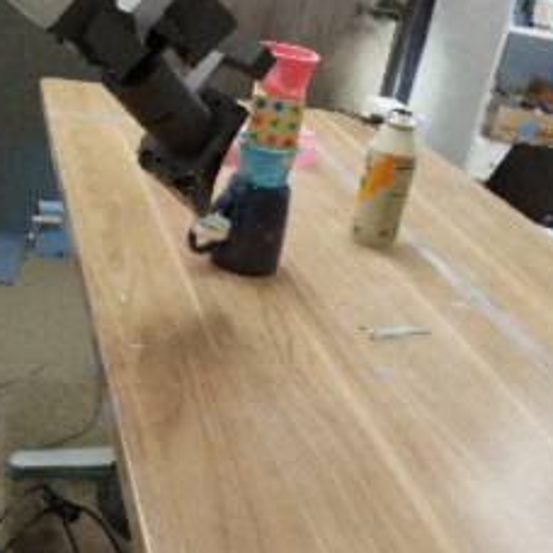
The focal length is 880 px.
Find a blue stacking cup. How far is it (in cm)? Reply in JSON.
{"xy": [265, 168], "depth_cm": 95.7}
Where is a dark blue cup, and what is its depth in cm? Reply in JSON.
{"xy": [265, 212], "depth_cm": 96.8}
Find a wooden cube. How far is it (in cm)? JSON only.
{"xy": [280, 120], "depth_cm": 94.2}
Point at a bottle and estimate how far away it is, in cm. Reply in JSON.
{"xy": [394, 166], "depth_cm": 110.0}
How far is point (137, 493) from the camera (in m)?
0.621
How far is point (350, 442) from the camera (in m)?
0.729
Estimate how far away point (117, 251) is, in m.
0.992
